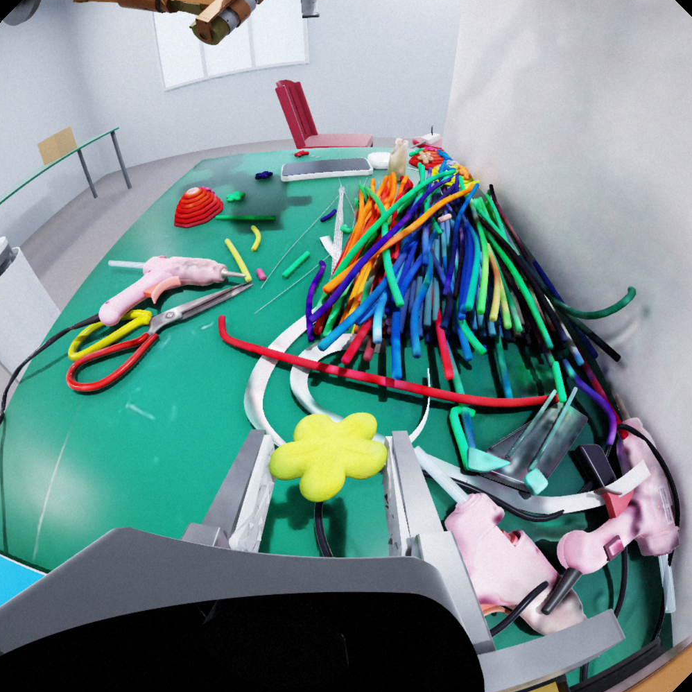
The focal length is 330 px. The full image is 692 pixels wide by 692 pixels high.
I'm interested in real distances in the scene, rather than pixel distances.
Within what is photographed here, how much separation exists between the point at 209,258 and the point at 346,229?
0.162 meters

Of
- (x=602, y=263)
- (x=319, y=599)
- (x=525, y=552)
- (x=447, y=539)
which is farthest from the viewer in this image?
(x=602, y=263)

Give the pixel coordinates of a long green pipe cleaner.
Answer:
(418,187)

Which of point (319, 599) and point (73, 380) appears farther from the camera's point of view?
point (73, 380)

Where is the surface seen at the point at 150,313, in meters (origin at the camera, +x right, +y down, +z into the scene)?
(-0.191, -0.032, 0.279)

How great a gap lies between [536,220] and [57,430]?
538 millimetres

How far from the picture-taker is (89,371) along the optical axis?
0.795 ft

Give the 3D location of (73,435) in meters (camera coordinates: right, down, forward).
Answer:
(-0.227, 0.075, 0.199)

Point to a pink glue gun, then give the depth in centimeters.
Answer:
(652, 538), 11.3 centimeters

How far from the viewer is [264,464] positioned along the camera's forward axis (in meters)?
0.080

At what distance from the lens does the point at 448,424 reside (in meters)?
0.207

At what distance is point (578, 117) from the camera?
8.13 inches

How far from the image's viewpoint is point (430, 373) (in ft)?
0.771

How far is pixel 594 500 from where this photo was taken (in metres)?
0.147

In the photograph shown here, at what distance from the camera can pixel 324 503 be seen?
17.6 cm

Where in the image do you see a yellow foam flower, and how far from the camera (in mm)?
(323, 440), 87 mm

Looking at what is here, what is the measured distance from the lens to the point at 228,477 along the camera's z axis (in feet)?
0.237

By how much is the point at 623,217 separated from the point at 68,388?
51.1cm

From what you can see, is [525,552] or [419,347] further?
[419,347]

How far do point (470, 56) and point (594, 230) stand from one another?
0.458m
